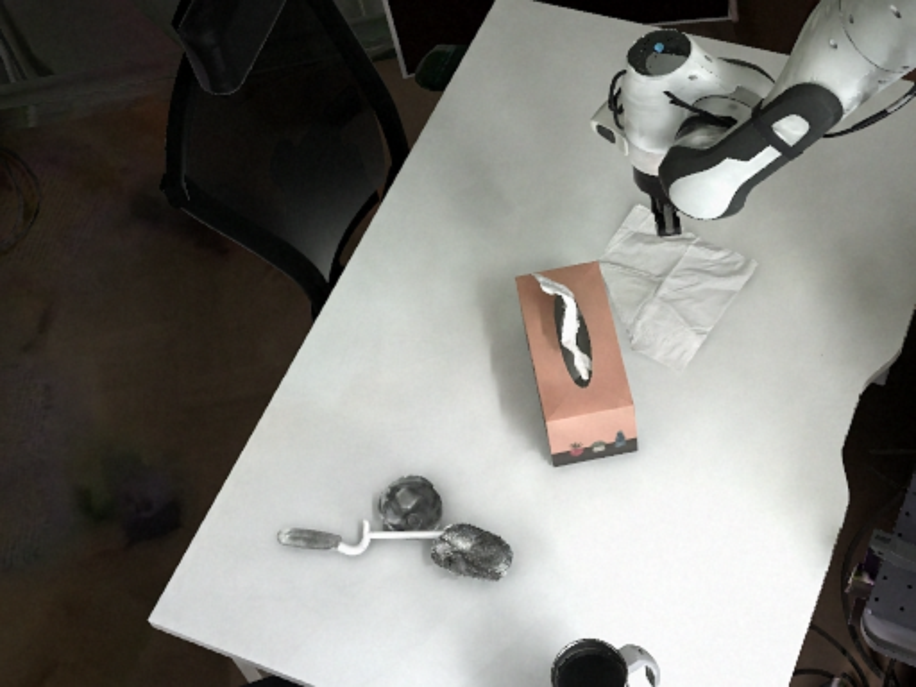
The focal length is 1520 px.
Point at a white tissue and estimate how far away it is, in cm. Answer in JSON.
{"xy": [668, 290], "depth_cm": 216.8}
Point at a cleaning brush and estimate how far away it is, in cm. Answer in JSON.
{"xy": [476, 550], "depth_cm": 193.5}
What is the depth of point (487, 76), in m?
2.444
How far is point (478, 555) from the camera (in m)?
1.931
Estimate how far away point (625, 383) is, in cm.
195.6
